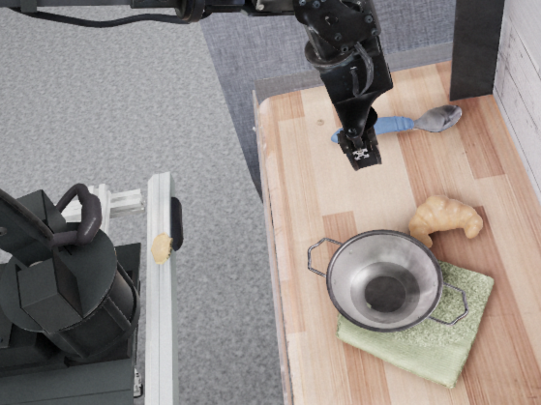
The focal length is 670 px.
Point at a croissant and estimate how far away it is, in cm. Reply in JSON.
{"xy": [465, 217], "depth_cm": 61.7}
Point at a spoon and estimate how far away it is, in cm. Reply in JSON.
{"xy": [442, 123], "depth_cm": 70.3}
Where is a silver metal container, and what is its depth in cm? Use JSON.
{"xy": [351, 278], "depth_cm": 60.3}
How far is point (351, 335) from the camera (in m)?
0.576
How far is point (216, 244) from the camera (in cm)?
138.9
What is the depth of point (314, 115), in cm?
74.7
